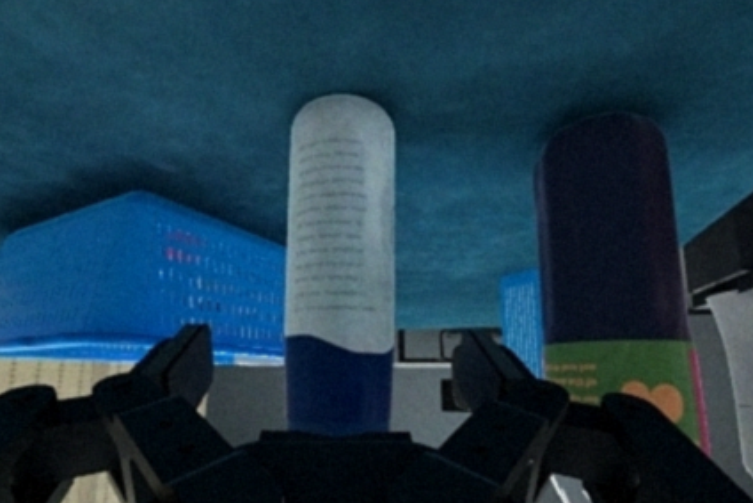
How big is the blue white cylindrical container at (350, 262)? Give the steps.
True span: about 13.8 cm
Opposite edges: (339, 94), (339, 423)
Span in pixels = 423 - 94 = 329 px
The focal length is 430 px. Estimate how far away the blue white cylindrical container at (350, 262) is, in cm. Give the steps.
Depth = focal length * true span / span in pixels = 430 * 13.8 / 329 = 18.0 cm
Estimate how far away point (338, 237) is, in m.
0.177
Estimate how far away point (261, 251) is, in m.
0.375
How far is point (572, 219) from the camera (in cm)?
19.5
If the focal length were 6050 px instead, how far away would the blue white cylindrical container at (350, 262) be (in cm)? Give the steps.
Depth = focal length * true span / span in pixels = 6050 * 13.8 / 329 = 253.8 cm
